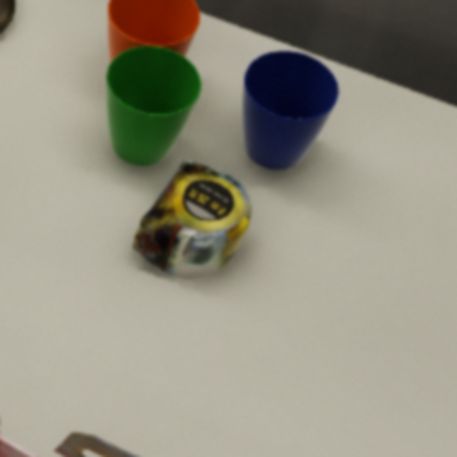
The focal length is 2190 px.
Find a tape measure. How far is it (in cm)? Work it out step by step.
Location: (191, 245)
Endpoints: (162, 271), (231, 177)
Span in the image = sqrt((231 - 162)**2 + (271 - 177)**2) = 117 px
Real span ~ 9.5 cm
Distance = focal length * real span / span in the image = 2190 * 9.5 / 117 = 177.8 cm
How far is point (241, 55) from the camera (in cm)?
191.9
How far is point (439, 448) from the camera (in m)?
1.67
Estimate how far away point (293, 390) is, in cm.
169.6
